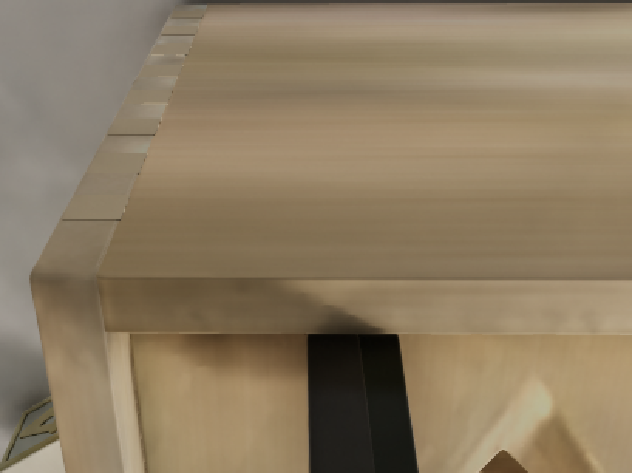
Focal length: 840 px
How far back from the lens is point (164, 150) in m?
0.142
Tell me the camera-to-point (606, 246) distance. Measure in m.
0.115
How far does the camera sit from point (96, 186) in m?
0.130
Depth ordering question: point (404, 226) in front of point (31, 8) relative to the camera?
yes
